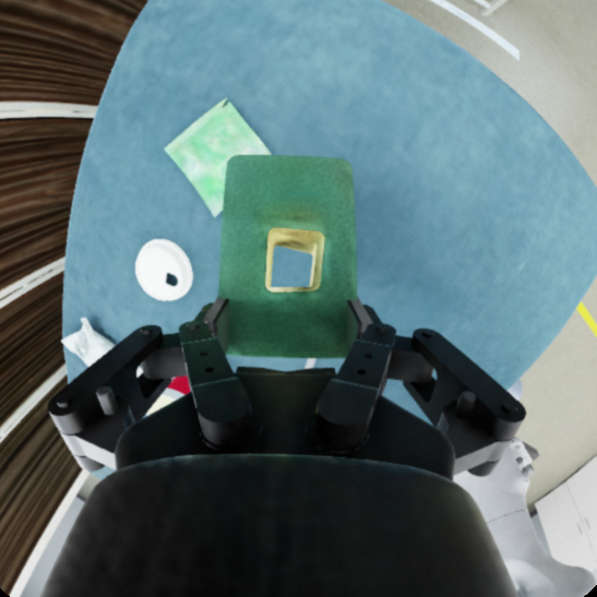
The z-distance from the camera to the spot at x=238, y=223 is 14.7 centimeters.
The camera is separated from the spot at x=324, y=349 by 14.4 centimeters.
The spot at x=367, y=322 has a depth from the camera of 12.2 centimeters.
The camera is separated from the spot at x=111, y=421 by 6.8 centimeters.
